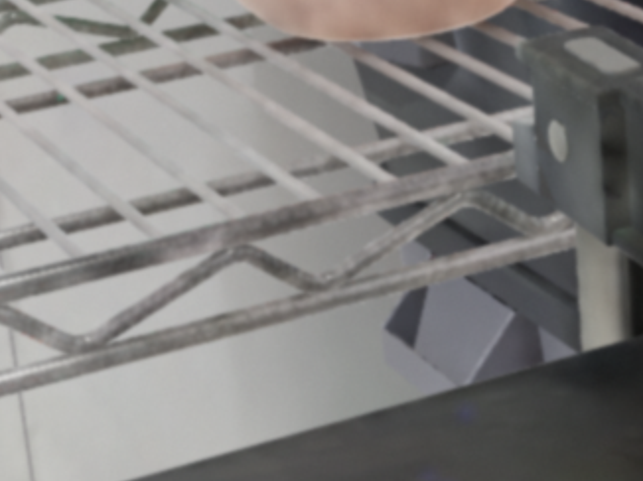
Q: Do you think point column 328, row 472 or point column 135, row 310 is closer to the camera?
A: point column 328, row 472
Q: From the camera, how far is point column 219, row 204 (centimetres)? Leave out the unit.
A: 62.8
Q: Guess how far point column 614, row 282 is from the lens. Report lengths in centimetres. Leave out the unit.
A: 42.7
